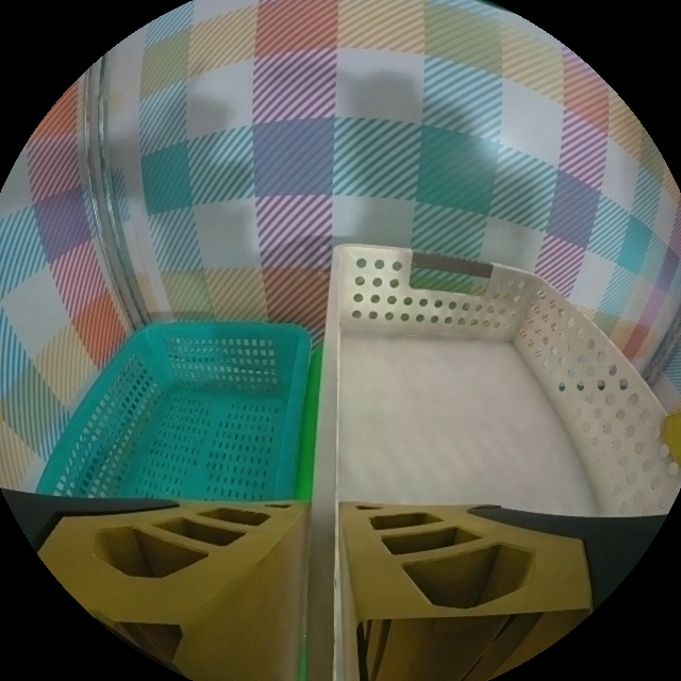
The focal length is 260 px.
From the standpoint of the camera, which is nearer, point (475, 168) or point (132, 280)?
point (475, 168)

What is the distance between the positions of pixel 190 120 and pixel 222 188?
104mm

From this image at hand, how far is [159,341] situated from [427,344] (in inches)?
13.60

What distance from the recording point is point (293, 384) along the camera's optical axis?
22.5cm

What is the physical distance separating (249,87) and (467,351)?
359mm

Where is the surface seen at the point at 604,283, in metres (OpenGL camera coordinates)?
(0.416, 0.090, -0.240)

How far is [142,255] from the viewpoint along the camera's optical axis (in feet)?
0.958

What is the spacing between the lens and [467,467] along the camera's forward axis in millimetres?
133

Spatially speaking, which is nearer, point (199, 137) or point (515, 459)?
point (515, 459)

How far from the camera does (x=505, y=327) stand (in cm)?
31.4

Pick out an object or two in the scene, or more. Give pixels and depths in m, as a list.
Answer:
- white plastic basket (377, 382): 0.190 m
- teal plastic basket (292, 403): 0.208 m

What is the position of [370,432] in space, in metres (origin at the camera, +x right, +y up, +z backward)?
(0.019, -0.058, -0.154)

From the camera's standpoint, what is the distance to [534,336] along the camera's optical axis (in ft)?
0.664

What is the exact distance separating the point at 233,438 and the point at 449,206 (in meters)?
0.370

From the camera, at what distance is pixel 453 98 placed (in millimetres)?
156

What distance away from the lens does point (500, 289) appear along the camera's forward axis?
20.9 cm

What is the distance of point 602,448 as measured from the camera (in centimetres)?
10.3
